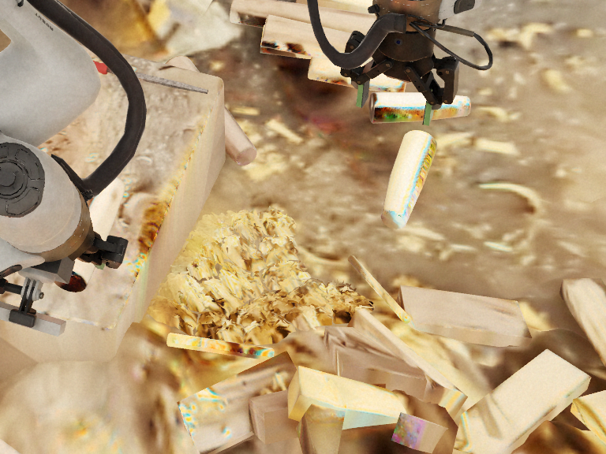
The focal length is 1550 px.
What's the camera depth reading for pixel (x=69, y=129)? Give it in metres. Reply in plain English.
Close to 1.95m.
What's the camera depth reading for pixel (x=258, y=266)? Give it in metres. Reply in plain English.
Close to 2.03m.
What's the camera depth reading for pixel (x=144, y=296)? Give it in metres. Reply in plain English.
Close to 1.89m.
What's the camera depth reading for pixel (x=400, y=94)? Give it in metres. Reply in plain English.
Close to 2.21m.
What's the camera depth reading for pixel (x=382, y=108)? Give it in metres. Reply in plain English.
Close to 2.19m.
